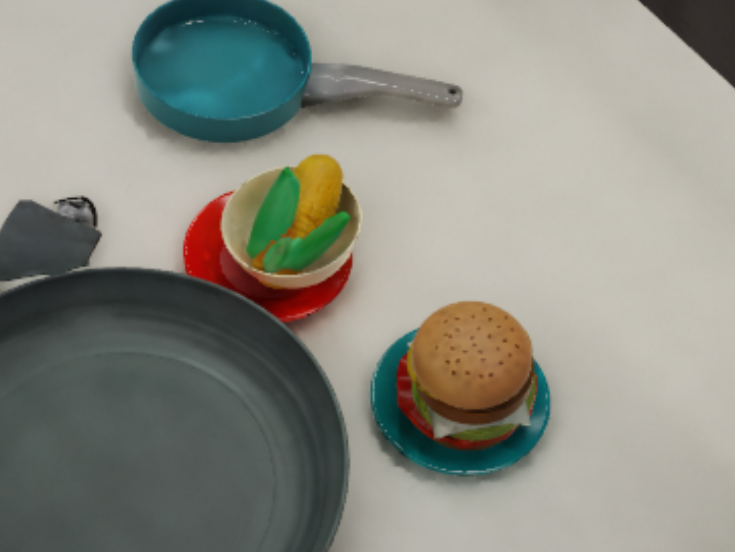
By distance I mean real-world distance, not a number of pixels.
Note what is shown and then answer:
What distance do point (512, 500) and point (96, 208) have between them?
0.312 m

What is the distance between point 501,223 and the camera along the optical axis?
0.946 metres

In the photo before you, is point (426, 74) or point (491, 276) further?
point (426, 74)

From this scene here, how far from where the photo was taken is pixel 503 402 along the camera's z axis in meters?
0.815

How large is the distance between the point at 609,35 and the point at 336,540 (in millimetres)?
428

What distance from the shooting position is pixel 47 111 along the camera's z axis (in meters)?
0.985

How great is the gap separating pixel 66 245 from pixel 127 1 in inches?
8.38

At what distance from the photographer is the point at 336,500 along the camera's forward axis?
788 millimetres

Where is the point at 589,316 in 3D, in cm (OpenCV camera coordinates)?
(13.2, 2.4, 90.6)

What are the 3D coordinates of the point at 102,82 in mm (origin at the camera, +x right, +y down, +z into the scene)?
(-170, -125, 1001)

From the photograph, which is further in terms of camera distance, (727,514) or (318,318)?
(318,318)

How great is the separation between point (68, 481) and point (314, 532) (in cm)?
13.4

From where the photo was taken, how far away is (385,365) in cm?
86.8

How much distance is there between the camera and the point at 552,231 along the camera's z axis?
0.943m

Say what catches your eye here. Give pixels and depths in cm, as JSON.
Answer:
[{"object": "yellow toy corn", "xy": [310, 198], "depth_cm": 88.1}, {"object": "teal frying pan", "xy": [212, 53], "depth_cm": 101.4}, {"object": "toy burger top bun", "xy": [471, 339], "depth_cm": 80.9}]

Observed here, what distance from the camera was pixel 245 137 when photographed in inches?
38.10

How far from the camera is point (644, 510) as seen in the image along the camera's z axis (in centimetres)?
82.9

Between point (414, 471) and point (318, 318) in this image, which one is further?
point (318, 318)
